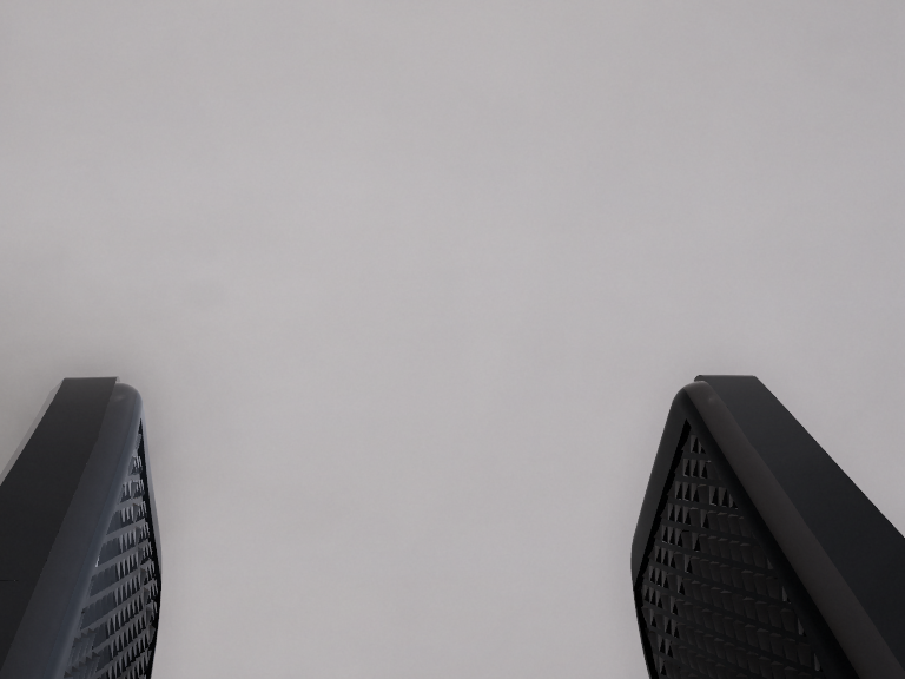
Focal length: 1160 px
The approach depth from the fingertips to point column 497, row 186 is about 0.04 metres.
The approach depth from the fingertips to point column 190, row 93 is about 0.05 metres.
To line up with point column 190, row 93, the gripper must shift left.
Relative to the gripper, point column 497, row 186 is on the right.
